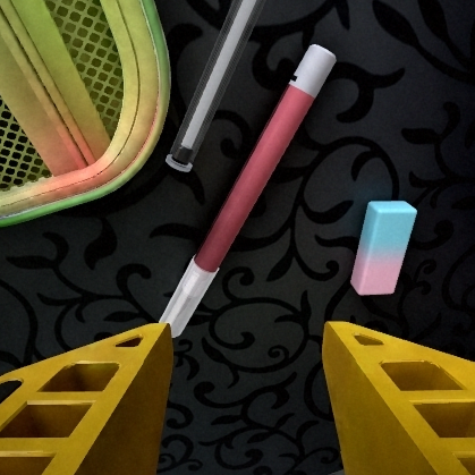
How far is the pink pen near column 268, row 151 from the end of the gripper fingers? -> Roughly 7.1 centimetres.
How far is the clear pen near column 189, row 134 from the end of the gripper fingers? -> Roughly 7.4 centimetres.
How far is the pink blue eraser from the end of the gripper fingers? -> Roughly 9.6 centimetres.
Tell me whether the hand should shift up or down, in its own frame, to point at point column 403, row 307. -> Down.
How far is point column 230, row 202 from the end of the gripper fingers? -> Roughly 6.4 centimetres.
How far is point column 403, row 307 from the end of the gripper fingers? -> Roughly 14.1 centimetres.
